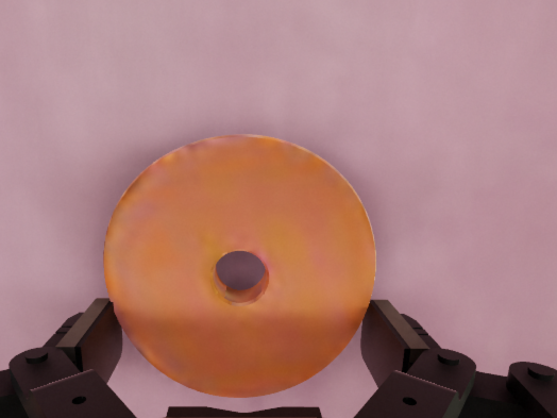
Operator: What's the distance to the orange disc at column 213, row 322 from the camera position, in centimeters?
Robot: 13.5
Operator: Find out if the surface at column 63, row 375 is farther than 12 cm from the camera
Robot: no
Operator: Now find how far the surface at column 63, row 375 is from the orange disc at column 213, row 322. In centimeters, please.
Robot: 5.4
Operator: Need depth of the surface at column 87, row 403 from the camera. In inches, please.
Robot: 2.8
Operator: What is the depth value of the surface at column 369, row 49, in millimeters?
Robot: 151
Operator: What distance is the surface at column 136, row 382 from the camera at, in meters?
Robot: 0.165
